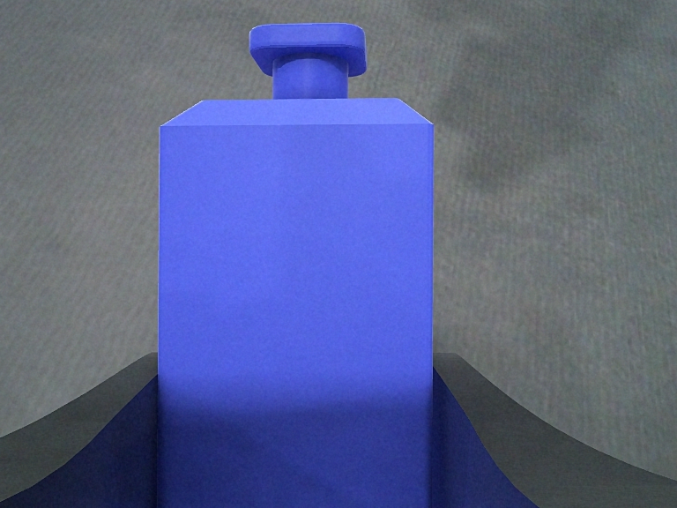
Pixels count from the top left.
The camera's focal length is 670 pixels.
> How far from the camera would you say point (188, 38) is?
38.0 cm from the camera.
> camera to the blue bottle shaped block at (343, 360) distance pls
I'd say 10.8 cm.
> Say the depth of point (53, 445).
It's about 8.3 cm away.
